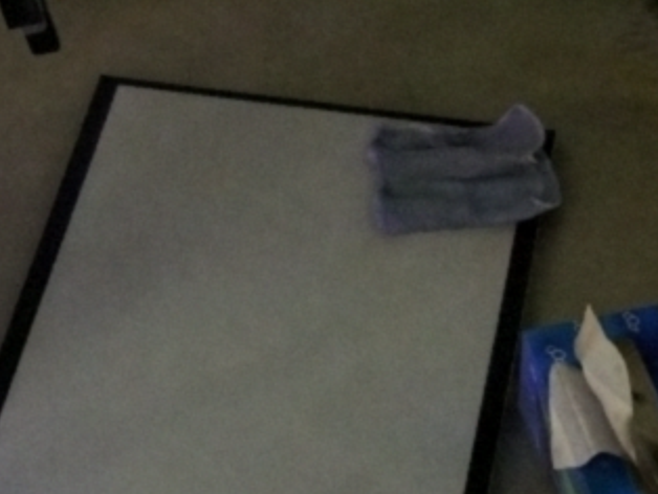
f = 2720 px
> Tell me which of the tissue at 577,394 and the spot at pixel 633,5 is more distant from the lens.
The spot at pixel 633,5
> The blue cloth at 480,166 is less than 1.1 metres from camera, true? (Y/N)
N
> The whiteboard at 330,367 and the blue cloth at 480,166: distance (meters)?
0.27 metres
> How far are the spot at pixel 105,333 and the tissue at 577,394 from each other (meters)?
0.43 metres
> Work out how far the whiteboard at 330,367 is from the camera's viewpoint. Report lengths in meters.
2.30 metres
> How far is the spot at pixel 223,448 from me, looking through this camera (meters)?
2.24 metres
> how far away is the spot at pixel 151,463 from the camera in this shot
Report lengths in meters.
2.23 metres
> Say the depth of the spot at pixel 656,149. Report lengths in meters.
2.50 metres
